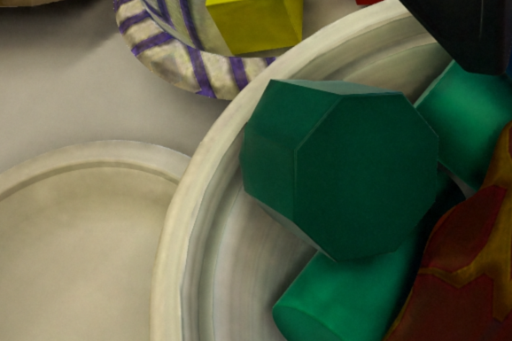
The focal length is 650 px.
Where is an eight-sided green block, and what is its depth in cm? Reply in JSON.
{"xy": [376, 151], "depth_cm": 14.7}
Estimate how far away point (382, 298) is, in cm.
16.2
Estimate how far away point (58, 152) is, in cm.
24.0
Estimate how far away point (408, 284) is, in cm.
16.8
